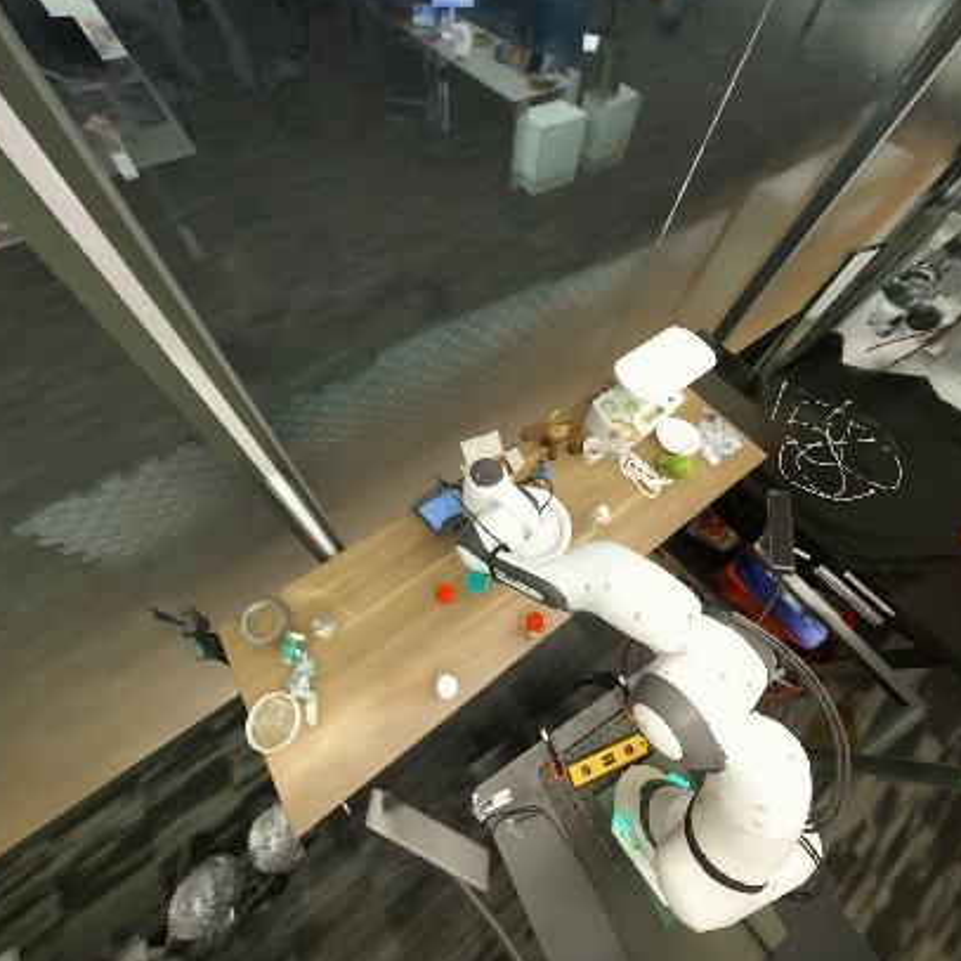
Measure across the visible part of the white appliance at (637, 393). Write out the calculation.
True size ≈ 36.7 cm
Edges: (595, 436), (696, 335)
Apparent size = sqrt((696 - 595)^2 + (436 - 335)^2) = 143 px
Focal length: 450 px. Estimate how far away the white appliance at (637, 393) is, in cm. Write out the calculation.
Distance = focal length * true size / apparent size = 450 * 36.7 / 143 = 115.5 cm
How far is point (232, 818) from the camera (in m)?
1.68
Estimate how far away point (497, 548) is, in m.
0.79
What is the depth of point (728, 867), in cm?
59.7
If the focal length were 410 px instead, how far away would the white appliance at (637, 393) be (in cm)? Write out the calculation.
Distance = focal length * true size / apparent size = 410 * 36.7 / 143 = 105.2 cm
